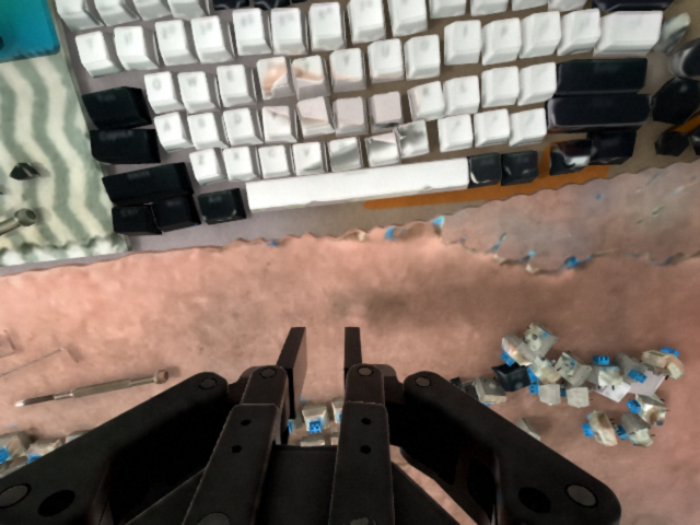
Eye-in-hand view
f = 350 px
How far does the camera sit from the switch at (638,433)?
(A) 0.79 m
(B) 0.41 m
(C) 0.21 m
C
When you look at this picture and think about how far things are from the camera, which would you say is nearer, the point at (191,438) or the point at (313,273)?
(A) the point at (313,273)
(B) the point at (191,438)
B
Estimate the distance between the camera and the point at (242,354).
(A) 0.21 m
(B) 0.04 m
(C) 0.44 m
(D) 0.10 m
A
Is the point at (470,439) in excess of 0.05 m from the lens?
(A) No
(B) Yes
B
